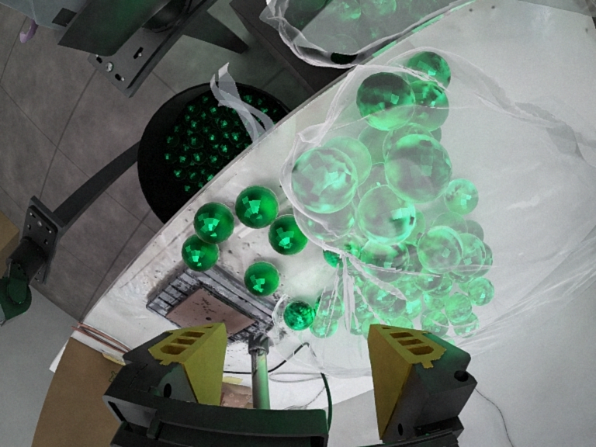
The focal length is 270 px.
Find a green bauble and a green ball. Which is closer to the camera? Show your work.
Green bauble: pixel (303, 313), depth ≈ 39.8 cm
Green ball: pixel (206, 255), depth ≈ 31.3 cm
Compare the depths: 31.3 < 39.8
Answer: green ball
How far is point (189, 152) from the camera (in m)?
0.788
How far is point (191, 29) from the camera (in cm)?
26.0
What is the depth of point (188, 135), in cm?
75.3
